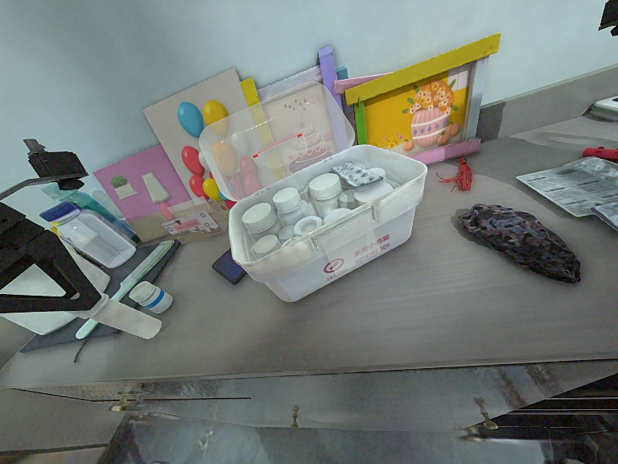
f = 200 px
Operator: Say the depth of the point at (471,168). Use cm. Digits only.
Robot: 31.5
Operator: How far does the black flat rectangular slab seen at (72,328) lie from the point of view of this shot in cm? Digits only.
Robot: 32.6
Operator: how far is the silver blister pack seen at (565,184) from the black flat rectangular slab seen at (72,328) in real life
Use cm. Digits only.
Robot: 73.7
